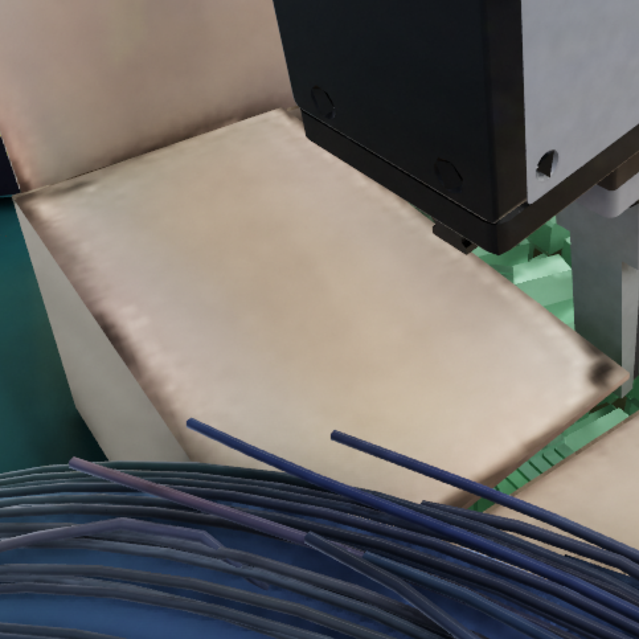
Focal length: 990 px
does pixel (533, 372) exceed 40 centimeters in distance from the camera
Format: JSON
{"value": false}
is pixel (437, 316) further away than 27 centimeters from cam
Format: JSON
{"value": false}
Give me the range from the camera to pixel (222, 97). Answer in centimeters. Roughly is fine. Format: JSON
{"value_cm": 26}
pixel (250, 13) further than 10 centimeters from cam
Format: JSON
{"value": true}
